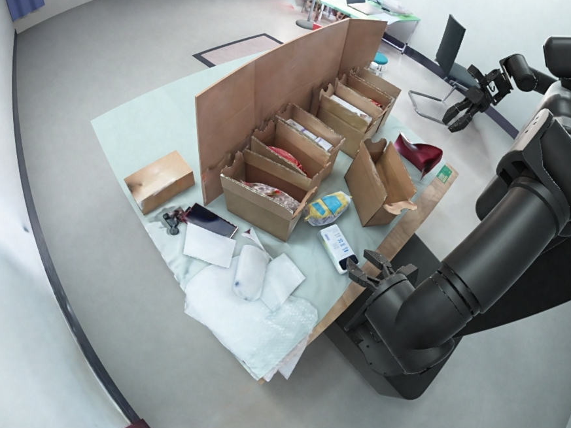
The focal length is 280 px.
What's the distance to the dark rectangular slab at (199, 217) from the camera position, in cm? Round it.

83 cm

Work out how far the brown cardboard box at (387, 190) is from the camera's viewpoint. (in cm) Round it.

93 cm

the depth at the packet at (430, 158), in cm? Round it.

101 cm

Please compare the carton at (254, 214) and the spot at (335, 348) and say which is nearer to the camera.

The carton at (254, 214)

